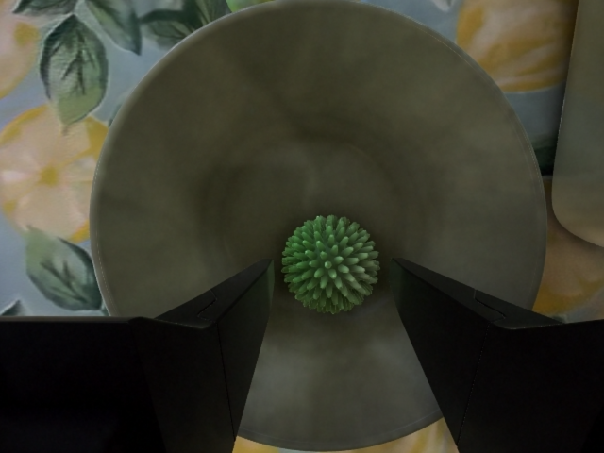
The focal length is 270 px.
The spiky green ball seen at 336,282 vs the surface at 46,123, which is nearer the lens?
the spiky green ball seen at 336,282

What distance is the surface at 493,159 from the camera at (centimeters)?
9.7 cm

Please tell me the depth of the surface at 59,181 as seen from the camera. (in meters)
0.149 m

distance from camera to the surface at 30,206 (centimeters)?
14.8 cm

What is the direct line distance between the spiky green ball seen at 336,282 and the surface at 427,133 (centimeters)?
7.6 cm

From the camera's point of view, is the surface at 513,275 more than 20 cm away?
no

